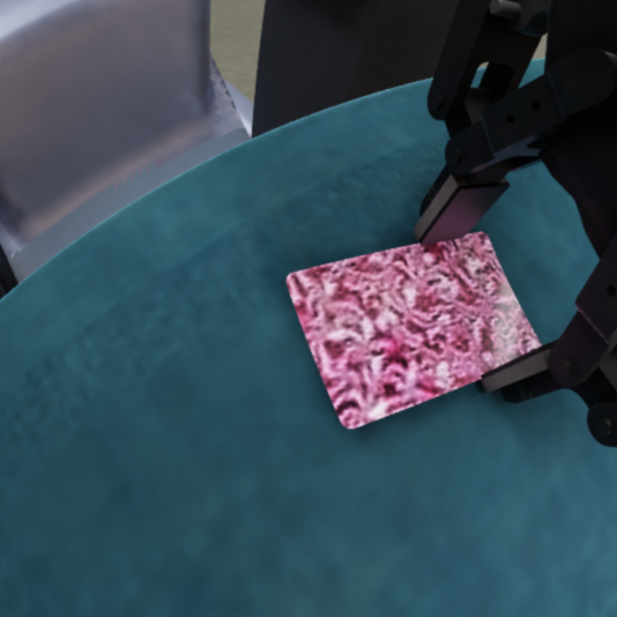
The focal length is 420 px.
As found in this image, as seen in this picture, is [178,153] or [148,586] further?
[178,153]

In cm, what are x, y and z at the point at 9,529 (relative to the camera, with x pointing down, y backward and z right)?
(6.5, -9.8, -9.9)

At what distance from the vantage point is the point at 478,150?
4.19 inches

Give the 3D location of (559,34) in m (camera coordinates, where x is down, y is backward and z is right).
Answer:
(-0.065, -0.069, 0.052)

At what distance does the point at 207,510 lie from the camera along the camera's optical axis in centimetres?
11.1

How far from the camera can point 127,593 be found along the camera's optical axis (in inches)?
3.83

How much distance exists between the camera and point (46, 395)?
0.384ft

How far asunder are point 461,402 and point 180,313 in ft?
0.327

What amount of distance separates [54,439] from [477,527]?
143 mm

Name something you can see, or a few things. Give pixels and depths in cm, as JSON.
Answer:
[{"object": "playing card", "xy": [388, 364], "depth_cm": 13.3}]

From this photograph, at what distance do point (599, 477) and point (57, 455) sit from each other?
7.92 inches

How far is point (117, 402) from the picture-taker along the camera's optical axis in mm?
120

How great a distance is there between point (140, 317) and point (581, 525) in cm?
18.1

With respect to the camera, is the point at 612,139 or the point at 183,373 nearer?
the point at 612,139

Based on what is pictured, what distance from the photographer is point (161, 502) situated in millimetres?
110

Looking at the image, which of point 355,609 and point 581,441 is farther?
point 581,441

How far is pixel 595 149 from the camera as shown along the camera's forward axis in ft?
0.234

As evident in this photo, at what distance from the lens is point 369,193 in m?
0.163
